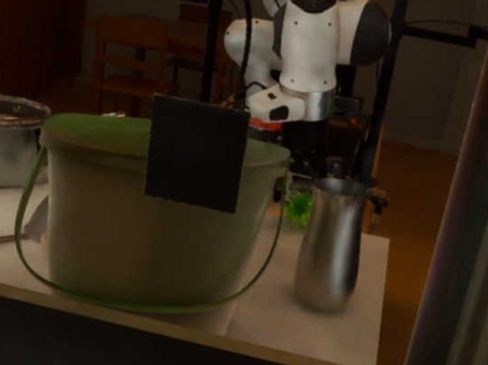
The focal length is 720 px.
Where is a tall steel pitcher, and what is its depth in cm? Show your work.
Pixel: (333, 270)
Edge pixels: (319, 309), (343, 179)
Size in the image = √((343 − 319)² + (309 − 179)²) = 132 px
True size ≈ 17.6 cm
Depth = focal length × true size / size in the image = 720 × 17.6 / 132 = 96.0 cm
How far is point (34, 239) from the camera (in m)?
1.008
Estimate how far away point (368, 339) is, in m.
0.897
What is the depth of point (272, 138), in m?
1.774
